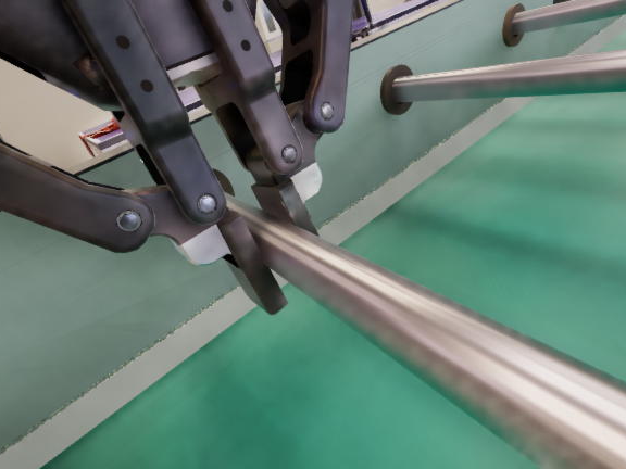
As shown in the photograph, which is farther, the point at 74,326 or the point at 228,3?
the point at 74,326

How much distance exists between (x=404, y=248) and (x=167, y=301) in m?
0.140

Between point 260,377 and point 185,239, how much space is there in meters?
0.096

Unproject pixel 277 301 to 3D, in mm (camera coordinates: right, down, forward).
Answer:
(-12, 22, 106)

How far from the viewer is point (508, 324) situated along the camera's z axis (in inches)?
5.58

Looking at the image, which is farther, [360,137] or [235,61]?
[360,137]

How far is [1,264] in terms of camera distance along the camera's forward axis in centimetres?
12.4

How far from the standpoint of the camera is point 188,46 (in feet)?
0.263

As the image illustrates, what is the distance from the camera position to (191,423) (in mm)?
147

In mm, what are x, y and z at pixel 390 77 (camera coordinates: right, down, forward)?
(50, -101, 212)

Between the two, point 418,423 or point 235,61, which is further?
point 418,423

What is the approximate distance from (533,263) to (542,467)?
0.146 m

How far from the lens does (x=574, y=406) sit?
0.040 meters

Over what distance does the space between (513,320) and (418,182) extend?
140 mm

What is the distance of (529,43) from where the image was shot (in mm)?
304

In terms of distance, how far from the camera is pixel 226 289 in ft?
0.615

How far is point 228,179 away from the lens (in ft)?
0.557
